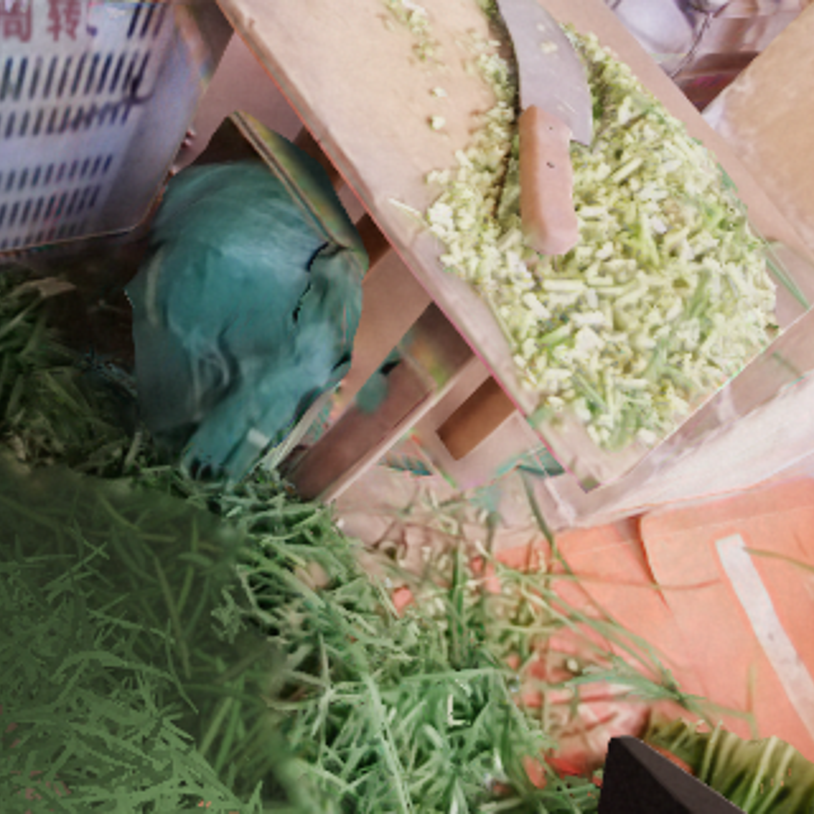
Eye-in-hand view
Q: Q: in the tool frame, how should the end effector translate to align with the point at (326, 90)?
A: 0.020 metres right; 0.085 metres up
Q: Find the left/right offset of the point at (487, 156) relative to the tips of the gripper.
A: 0.118 metres right
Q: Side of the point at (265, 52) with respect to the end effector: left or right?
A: left
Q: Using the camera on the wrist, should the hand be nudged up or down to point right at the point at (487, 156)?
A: up
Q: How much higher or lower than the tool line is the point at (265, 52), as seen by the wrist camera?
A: 0.105 metres up
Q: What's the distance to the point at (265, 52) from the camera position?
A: ~0.452 metres
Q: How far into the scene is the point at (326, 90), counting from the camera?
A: ~0.454 metres
